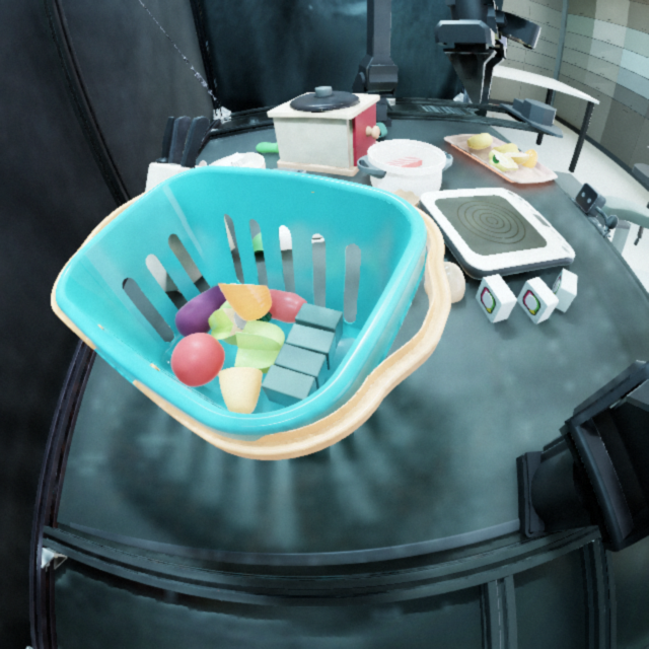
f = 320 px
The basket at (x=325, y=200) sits 9 inches from the camera.
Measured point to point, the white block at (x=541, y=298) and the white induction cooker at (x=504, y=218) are 5 inches apart.
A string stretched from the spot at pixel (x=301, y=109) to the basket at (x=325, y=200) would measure 12 inches.
